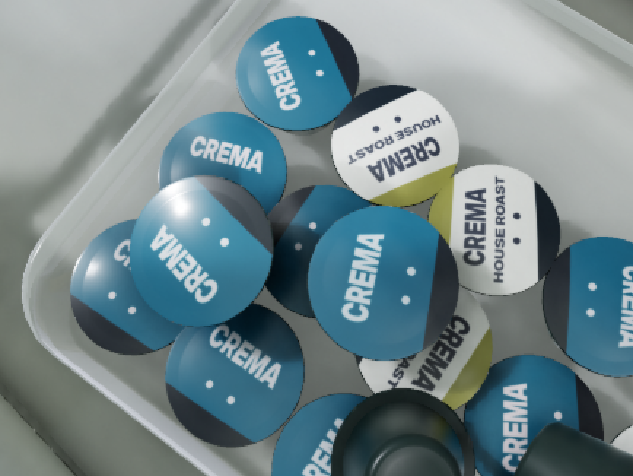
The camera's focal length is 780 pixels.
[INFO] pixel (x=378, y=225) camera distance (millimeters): 203
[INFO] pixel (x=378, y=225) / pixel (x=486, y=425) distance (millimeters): 66
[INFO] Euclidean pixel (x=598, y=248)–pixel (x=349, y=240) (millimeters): 77
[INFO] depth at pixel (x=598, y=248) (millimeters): 226
